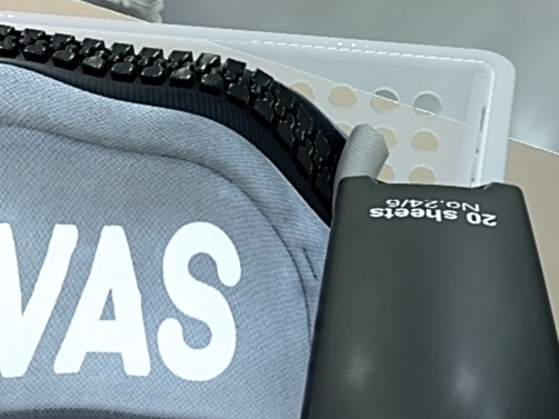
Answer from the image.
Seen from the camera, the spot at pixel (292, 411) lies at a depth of 26 cm.
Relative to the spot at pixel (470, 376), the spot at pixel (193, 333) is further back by 15 cm.
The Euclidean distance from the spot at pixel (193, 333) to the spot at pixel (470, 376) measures 16 cm.
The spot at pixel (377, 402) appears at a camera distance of 10 cm.
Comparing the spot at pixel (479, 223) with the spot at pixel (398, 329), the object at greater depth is the spot at pixel (479, 223).
